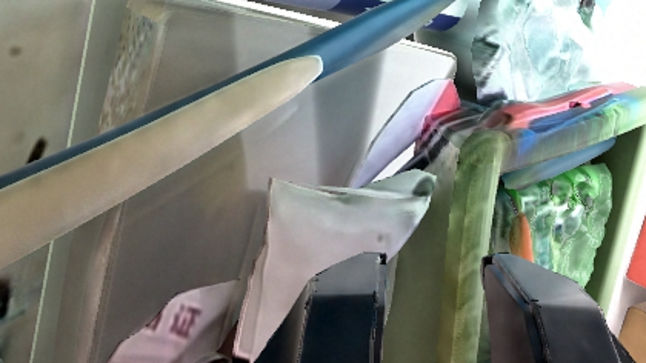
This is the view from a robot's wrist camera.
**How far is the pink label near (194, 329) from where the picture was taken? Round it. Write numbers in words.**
nineteen centimetres

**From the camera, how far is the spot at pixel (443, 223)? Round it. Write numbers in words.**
twenty-one centimetres

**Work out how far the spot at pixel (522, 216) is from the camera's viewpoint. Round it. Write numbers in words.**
twenty-one centimetres

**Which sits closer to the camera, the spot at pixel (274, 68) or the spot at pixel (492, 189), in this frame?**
the spot at pixel (274, 68)

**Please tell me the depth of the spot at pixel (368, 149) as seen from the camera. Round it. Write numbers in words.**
twenty-one centimetres

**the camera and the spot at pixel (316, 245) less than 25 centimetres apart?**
yes

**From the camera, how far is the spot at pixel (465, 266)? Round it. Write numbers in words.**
twenty centimetres

